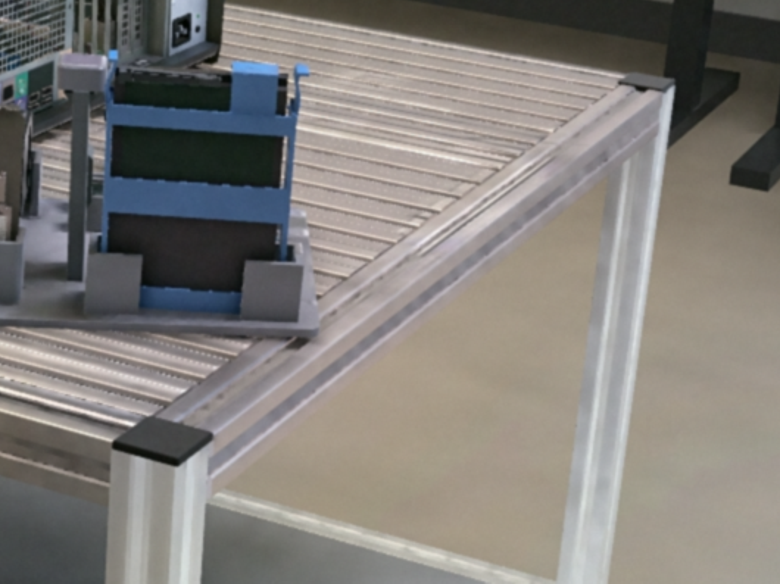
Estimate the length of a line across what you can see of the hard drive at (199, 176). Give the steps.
Real size ≈ 15.1 cm
Edges: (190, 311), (207, 69)
Apparent size = √((207 − 190)² + (311 − 69)²) = 243 px
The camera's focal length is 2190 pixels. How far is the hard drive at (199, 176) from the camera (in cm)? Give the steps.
Depth = focal length × real size ÷ apparent size = 2190 × 15.1 ÷ 243 = 136.1 cm
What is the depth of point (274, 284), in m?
1.302
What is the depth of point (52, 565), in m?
2.085
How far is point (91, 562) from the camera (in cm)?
209.6
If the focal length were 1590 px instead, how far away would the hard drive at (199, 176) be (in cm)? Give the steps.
Depth = focal length × real size ÷ apparent size = 1590 × 15.1 ÷ 243 = 98.8 cm
